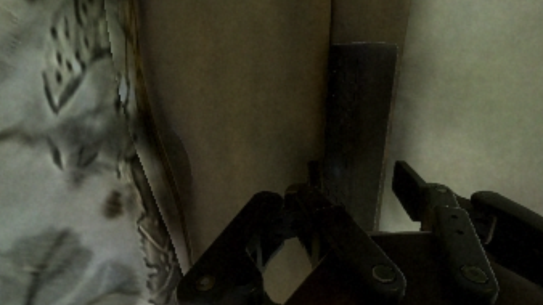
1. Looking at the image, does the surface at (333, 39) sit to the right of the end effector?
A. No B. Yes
A. No
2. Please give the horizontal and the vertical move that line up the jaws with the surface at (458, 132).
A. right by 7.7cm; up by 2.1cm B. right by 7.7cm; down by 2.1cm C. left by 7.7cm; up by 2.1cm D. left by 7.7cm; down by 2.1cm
A. right by 7.7cm; up by 2.1cm
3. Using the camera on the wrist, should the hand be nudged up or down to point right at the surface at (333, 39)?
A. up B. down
A. up
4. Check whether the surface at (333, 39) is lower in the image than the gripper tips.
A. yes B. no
B. no
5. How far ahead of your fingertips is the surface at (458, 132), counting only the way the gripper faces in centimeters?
2.0cm
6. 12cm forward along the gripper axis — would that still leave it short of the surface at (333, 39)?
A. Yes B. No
B. No
